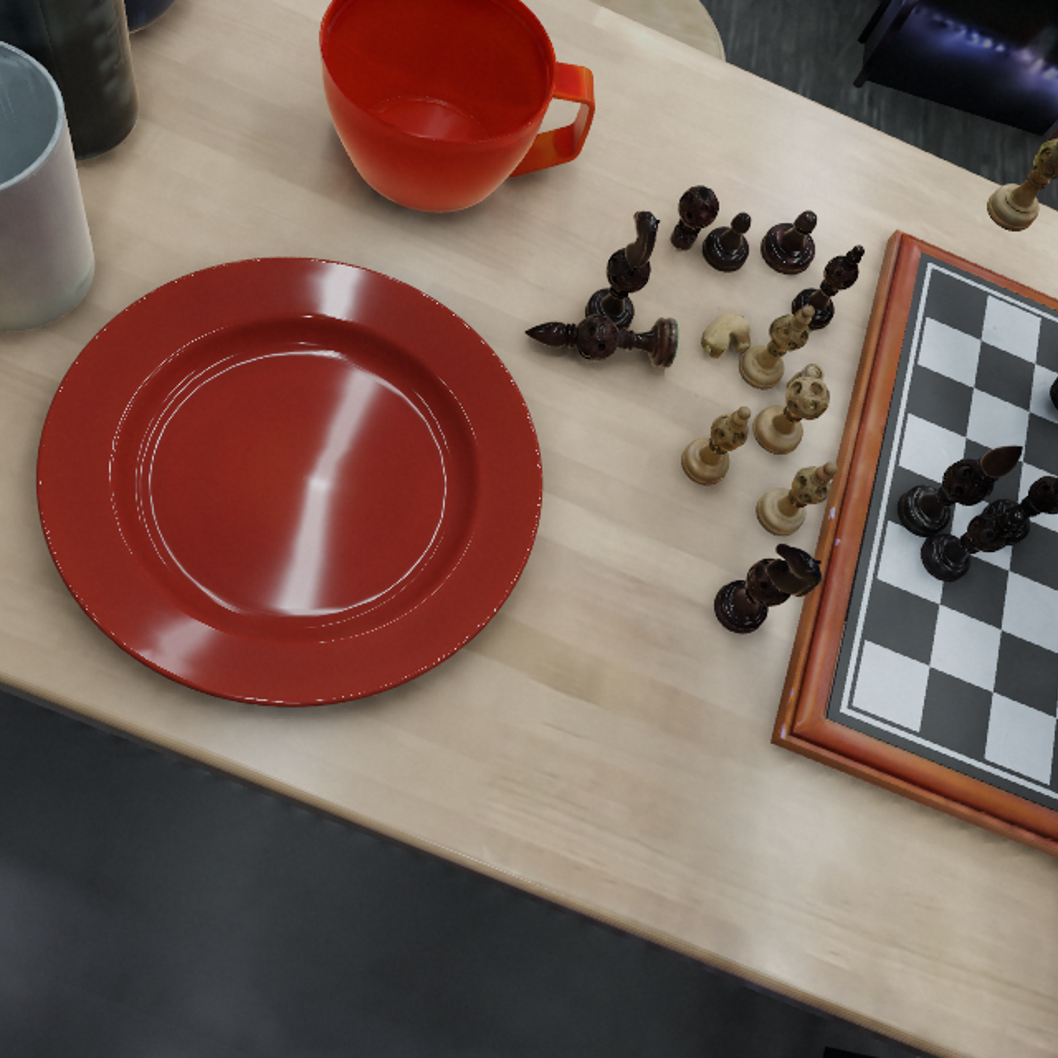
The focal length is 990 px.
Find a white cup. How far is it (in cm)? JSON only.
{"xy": [4, 242], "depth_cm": 46.4}
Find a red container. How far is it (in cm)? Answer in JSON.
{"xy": [390, 106], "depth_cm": 64.6}
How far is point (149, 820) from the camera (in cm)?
136.1
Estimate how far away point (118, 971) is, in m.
1.284
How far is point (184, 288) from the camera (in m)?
0.538
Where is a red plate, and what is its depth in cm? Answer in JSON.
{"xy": [400, 496], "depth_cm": 54.1}
